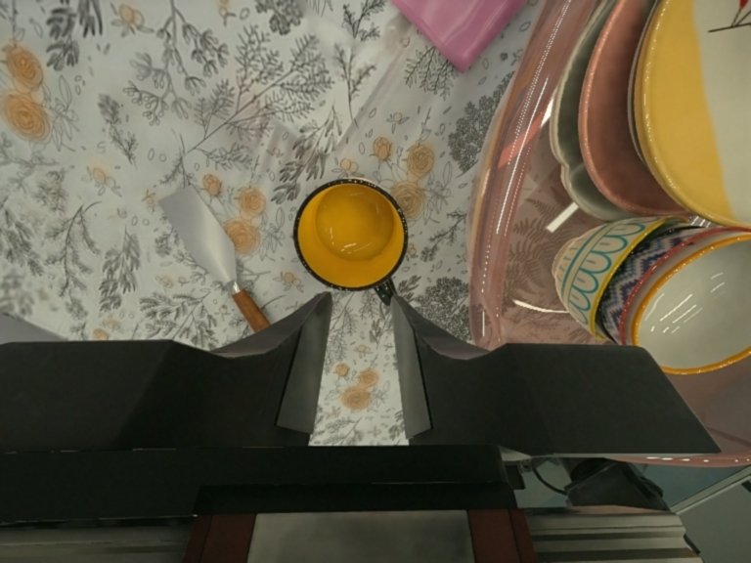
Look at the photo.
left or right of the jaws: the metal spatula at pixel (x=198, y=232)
Left.
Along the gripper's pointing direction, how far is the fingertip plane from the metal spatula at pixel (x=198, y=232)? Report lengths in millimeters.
130 millimeters.
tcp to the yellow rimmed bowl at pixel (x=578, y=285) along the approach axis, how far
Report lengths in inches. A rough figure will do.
2 inches.
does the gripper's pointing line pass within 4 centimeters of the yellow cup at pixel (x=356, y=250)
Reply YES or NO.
NO.
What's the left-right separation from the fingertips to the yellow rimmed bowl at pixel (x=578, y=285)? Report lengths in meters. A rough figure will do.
Right 0.19 meters.
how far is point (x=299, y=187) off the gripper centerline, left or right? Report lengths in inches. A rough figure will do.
Left 3 inches.
